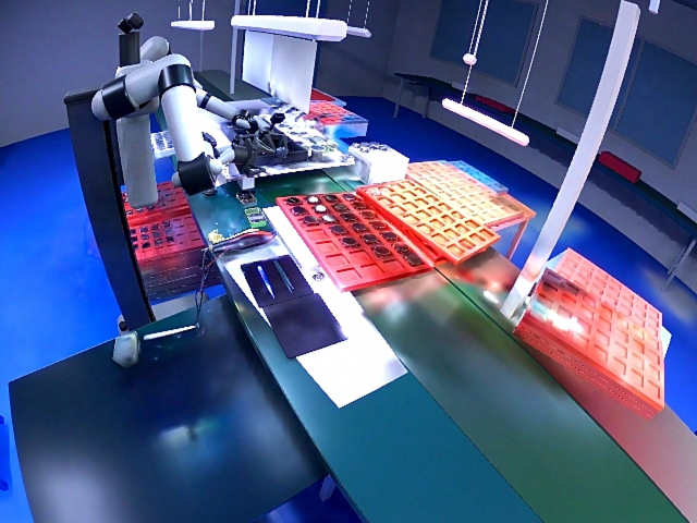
What distance separates the white box at pixel (396, 166) from the camera? I need it in m. No need to be exact.
=> 1.5m
So is the red tray at pixel (347, 270) further from the camera than 2.1m, would you say? Yes or no?
=> No
Let me check the distance from the white box at pixel (396, 166) to the red tray at pixel (347, 270). I need it in m. No need to be exact.
=> 0.7m
Quick one: the spot at (218, 496) or the spot at (255, 67), which is farther out from the camera?
=> The spot at (255, 67)
What is the Euclidean distance between the spot at (218, 496) and the empty tray at pixel (405, 202)? I need it in m. No need to be exact.
=> 1.1m
